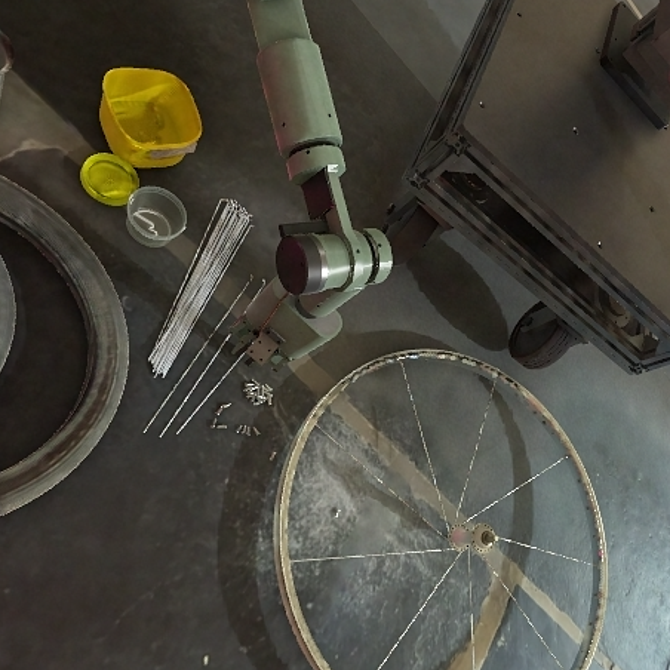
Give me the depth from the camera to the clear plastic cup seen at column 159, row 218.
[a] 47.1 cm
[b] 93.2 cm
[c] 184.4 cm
b
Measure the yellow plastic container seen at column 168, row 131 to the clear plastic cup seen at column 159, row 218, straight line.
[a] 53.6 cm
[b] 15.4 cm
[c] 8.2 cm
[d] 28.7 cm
b
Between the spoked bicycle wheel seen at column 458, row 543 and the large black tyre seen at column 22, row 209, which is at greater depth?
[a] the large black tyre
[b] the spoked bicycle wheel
b
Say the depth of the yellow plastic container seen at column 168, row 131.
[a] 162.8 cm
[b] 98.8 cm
b
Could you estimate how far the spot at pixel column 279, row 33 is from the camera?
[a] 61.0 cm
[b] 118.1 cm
a
